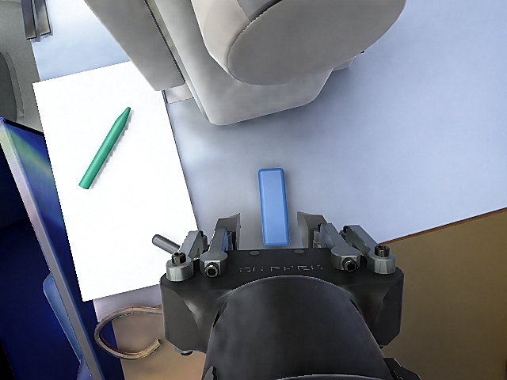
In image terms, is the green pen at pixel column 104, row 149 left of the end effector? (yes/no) yes
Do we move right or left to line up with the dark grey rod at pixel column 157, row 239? left
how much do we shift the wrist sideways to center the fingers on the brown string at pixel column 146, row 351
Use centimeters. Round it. left 10
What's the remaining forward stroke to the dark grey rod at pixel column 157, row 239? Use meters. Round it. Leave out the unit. 0.02
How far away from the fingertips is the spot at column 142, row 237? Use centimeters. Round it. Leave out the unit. 12
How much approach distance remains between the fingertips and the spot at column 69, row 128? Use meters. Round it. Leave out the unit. 0.06
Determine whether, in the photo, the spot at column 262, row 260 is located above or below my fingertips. below
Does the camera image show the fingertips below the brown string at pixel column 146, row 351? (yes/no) no
